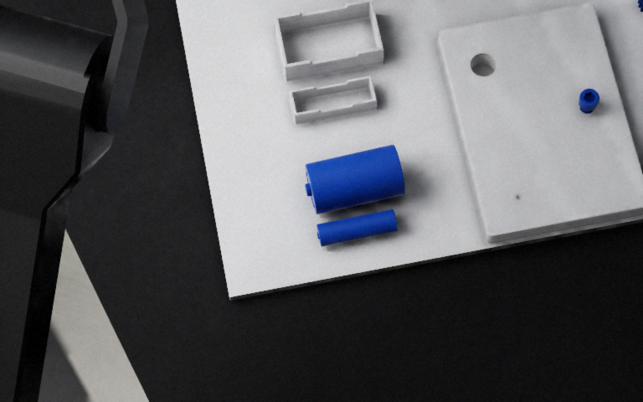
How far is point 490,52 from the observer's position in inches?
44.93

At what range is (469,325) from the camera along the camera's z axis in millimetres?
1089

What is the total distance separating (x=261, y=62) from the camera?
1.16 metres

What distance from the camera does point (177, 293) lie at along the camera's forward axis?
1.10m

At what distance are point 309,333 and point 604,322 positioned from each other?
0.18 m

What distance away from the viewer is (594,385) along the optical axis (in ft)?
3.51

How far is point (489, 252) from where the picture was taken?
1.11 metres

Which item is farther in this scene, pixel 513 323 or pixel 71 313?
pixel 71 313

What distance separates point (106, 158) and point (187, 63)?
8.6 cm

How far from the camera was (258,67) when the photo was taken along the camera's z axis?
45.58 inches

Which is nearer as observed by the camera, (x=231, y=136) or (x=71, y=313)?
(x=231, y=136)

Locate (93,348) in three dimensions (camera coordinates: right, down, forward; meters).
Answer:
(-0.206, 0.134, 1.575)

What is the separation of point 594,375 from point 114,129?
38.6cm

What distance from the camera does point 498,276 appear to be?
1.10 metres

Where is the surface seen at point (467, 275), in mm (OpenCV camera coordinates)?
(92, 47, 1102)

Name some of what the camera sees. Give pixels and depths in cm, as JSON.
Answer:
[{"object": "small blue fastener", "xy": [585, 96], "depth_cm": 111.5}, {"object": "thin blue cylinder", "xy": [366, 229], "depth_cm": 109.6}, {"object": "large blue cylinder", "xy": [331, 180], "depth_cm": 108.8}]

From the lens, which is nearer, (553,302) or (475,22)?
(553,302)

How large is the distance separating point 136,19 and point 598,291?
403 millimetres
